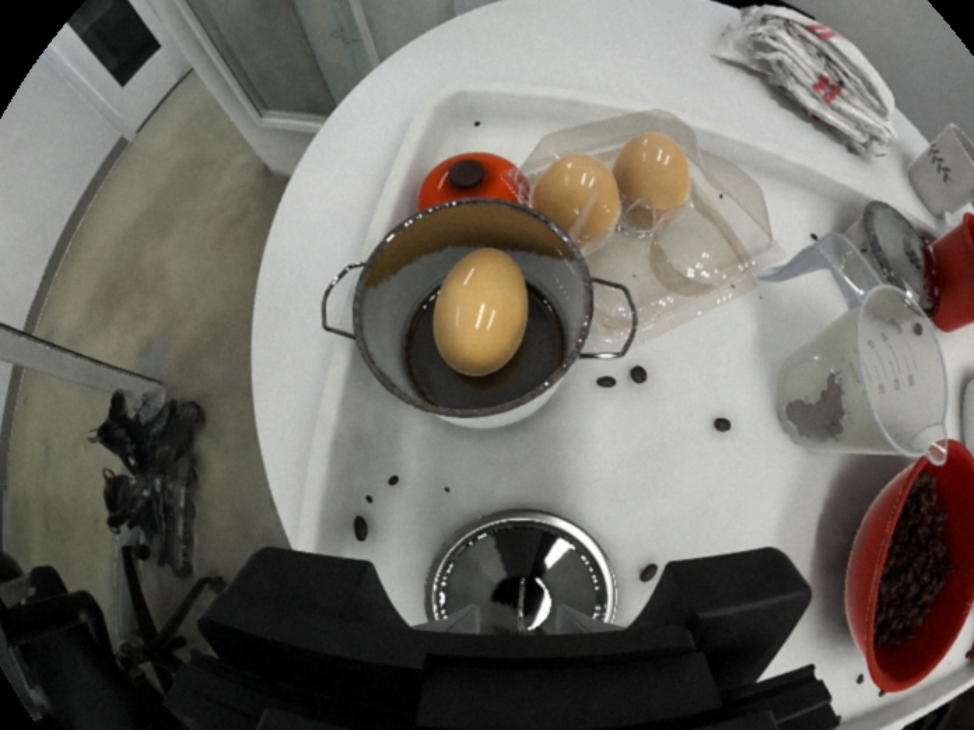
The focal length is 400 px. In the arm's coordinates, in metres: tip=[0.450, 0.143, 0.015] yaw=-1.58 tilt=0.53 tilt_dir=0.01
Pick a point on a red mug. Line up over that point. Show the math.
Red mug: pixel (948, 313)
Where the gripper would land: (519, 584)
Error right in the picture ≈ 0.369 m
Error up in the picture ≈ 0.161 m
Picture right, in the arm's axes = (cos(yaw), sin(yaw)) = (cos(-1.58), sin(-1.58)) = (-0.009, -1.000)
Picture up, in the arm's axes = (-sin(yaw), cos(yaw)) = (1.000, -0.009)
Move = error right × picture right + error up × picture up = 0.369 × (-0.009, -1.000) + 0.161 × (1.000, -0.009) = (0.158, -0.370) m
Goal = tip + move = (0.450, 0.143) + (0.158, -0.370) = (0.608, -0.227) m
Length of the move = √(0.158² + (-0.370)²) = 0.402 m
Lined up before moving (within 0.02 m)? 0.402 ≥ 0.02, so no
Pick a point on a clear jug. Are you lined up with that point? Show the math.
Clear jug: pixel (823, 388)
Where the gripper would land: (519, 584)
Error right in the picture ≈ 0.145 m
Error up in the picture ≈ 0.090 m
Picture right, in the arm's axes = (cos(yaw), sin(yaw)) = (cos(-1.58), sin(-1.58)) = (-0.009, -1.000)
Picture up, in the arm's axes = (-sin(yaw), cos(yaw)) = (1.000, -0.009)
Move = error right × picture right + error up × picture up = 0.145 × (-0.009, -1.000) + 0.090 × (1.000, -0.009) = (0.089, -0.146) m
Goal = tip + move = (0.450, 0.143) + (0.089, -0.146) = (0.539, -0.003) m
Length of the move = √(0.089² + (-0.146)²) = 0.171 m
Lined up (within 0.02 m)? 0.171 ≥ 0.02, so no
